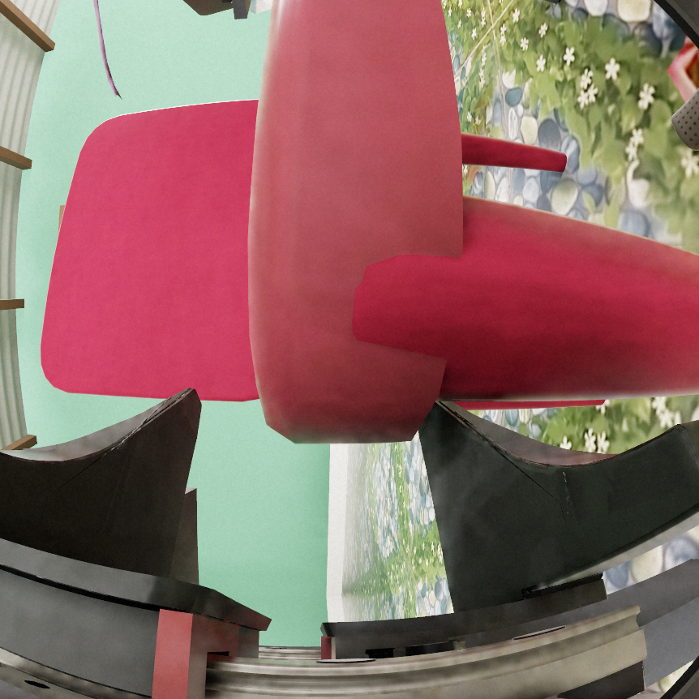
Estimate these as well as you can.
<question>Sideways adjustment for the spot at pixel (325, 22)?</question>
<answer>Probably 0.006 m to the right.</answer>
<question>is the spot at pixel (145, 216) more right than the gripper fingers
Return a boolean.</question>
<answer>False</answer>
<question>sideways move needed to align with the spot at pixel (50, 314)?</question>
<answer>Probably 0.263 m to the left.</answer>
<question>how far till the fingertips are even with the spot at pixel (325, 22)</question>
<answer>0.006 m or so.</answer>
